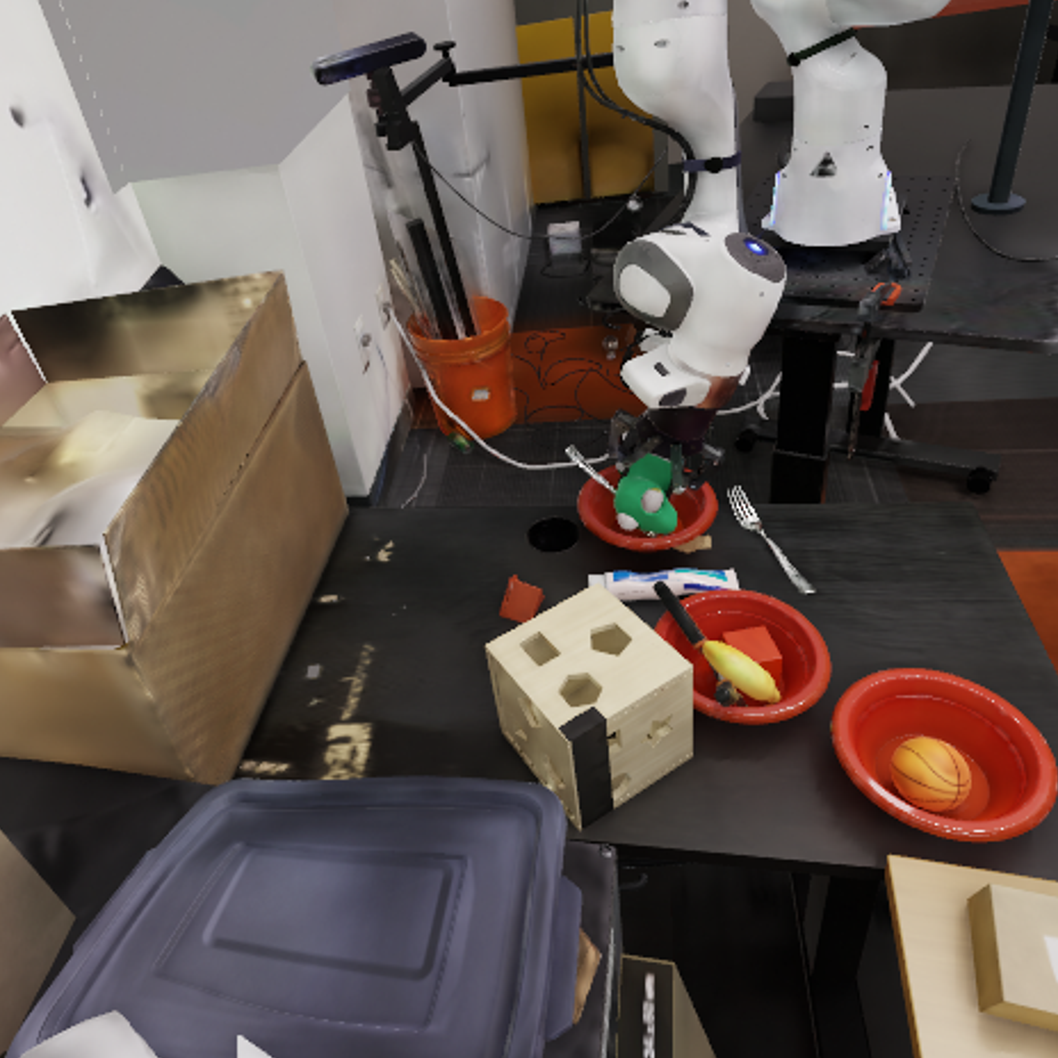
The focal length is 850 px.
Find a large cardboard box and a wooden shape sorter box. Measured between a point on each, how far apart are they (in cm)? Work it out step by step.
Large cardboard box: pixel (220, 605), depth ≈ 90.8 cm
Wooden shape sorter box: pixel (571, 696), depth ≈ 93.8 cm
Difference across the image ≈ 39.6 cm
Depth difference = 93.8 - 90.8 = 3.0 cm
Straight-line distance = √(difference across the image² + depth difference²) = √(39.6² + 3.0²) = 39.7 cm
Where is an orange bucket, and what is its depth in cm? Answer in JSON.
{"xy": [457, 372], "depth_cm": 253.3}
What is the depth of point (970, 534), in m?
1.034
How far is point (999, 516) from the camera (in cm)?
201.3
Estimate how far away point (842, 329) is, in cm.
113.4
